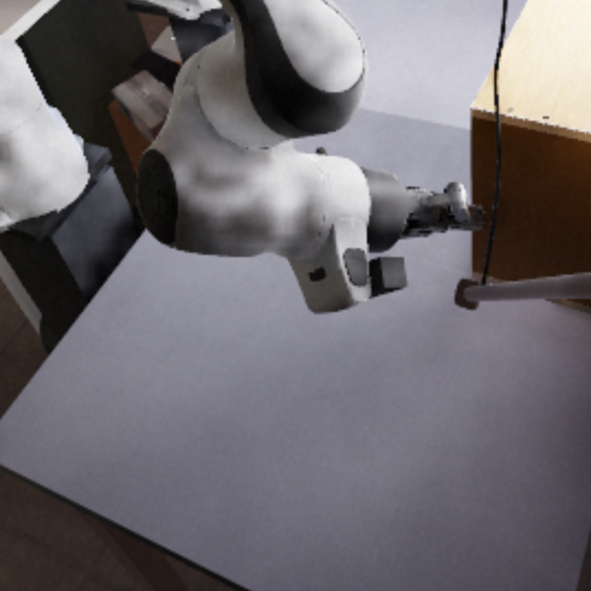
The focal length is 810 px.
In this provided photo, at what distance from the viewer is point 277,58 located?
525 mm

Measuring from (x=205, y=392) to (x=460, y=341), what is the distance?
0.281 metres

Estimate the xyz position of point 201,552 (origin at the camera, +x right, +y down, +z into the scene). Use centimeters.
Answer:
(-8.8, 23.5, 80.7)

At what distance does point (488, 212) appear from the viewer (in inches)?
32.72

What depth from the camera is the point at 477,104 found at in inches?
28.66

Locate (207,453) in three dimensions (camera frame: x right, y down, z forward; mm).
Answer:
(-89, 157, 863)

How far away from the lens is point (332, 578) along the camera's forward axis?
773 millimetres

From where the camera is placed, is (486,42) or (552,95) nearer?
(552,95)

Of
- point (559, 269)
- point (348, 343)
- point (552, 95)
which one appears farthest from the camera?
point (348, 343)

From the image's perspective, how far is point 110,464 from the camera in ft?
2.867

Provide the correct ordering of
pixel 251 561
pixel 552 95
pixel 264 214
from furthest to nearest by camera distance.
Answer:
pixel 251 561
pixel 552 95
pixel 264 214

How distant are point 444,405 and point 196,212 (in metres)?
0.391

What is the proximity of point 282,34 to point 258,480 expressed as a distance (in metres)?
0.473

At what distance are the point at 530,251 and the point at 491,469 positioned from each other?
0.726ft

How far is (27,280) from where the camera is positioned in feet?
4.090

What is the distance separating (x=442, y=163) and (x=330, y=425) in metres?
0.390

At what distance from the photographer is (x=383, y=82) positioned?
3.816ft

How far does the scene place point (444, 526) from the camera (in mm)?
783

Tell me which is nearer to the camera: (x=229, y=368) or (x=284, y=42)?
(x=284, y=42)

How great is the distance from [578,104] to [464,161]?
33.8 cm

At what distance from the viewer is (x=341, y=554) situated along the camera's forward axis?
78.4 cm

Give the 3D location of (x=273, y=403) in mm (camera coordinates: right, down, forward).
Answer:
(-23, 110, 884)

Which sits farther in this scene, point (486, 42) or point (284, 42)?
point (486, 42)
